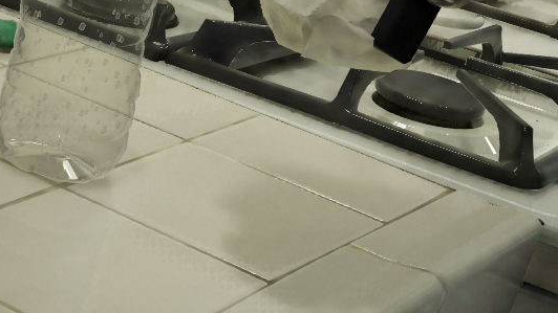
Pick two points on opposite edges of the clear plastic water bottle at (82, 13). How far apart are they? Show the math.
Physical span ≈ 5.6 cm
Edges: (21, 1), (149, 26)
Span in pixels = √((149 − 21)² + (26 − 1)²) = 130 px
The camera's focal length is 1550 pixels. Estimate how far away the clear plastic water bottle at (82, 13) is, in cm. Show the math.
Depth = focal length × physical span ÷ span in pixels = 1550 × 5.6 ÷ 130 = 66.8 cm
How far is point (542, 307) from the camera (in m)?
0.76
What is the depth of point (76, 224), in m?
0.63
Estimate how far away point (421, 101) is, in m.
0.94
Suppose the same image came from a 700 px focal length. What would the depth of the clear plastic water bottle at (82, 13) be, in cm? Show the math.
Depth = focal length × physical span ÷ span in pixels = 700 × 5.6 ÷ 130 = 30.2 cm
